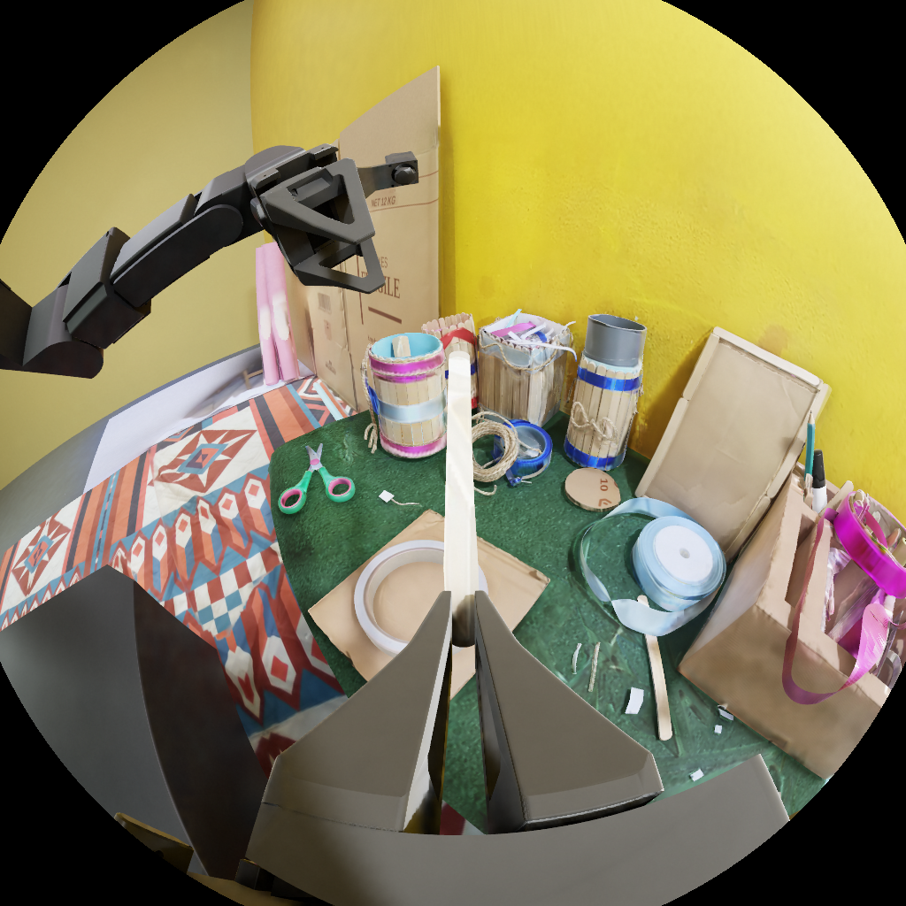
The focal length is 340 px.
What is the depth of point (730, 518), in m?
0.243
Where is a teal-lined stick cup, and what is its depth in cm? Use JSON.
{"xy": [420, 404], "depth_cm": 34.2}
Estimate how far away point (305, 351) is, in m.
1.334
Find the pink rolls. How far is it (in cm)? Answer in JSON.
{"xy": [279, 326], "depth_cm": 115.1}
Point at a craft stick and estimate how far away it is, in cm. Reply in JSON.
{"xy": [458, 511], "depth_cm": 11.7}
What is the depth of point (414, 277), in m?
0.533
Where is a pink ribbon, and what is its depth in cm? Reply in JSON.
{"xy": [793, 637], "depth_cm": 9.6}
